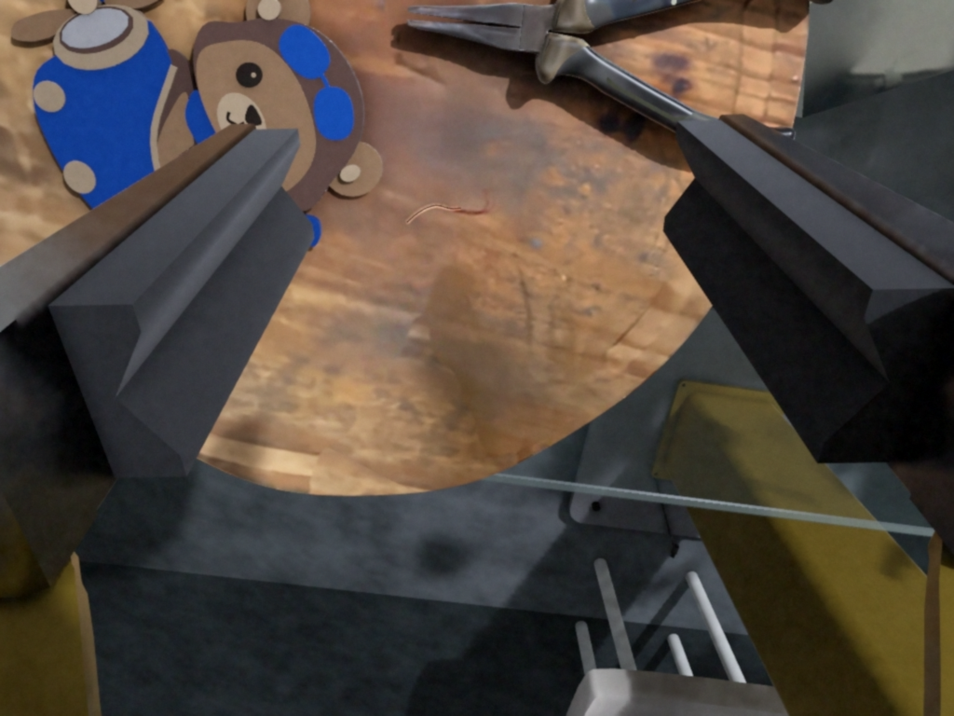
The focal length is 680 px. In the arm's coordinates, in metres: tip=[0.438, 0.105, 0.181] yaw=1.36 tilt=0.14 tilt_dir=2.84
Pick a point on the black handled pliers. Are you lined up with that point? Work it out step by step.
Black handled pliers: pixel (561, 58)
Where the gripper would land: (475, 115)
Offset right in the picture ≈ 0.032 m
Offset up in the picture ≈ 0.020 m
Picture right, in the arm's axes = (cos(yaw), sin(yaw)) = (cos(1.36), sin(1.36)) = (0.209, 0.978)
Picture up, in the arm's axes = (-sin(yaw), cos(yaw)) = (-0.978, 0.209)
Move = offset right × picture right + offset up × picture up = 0.032 × (0.209, 0.978) + 0.020 × (-0.978, 0.209) = (-0.013, 0.035) m
Goal = tip + move = (0.438, 0.105) + (-0.013, 0.035) = (0.425, 0.140) m
Length of the move = √((-0.013)² + 0.035²) = 0.037 m
Lined up (within 0.02 m)? 0.037 ≥ 0.02, so no
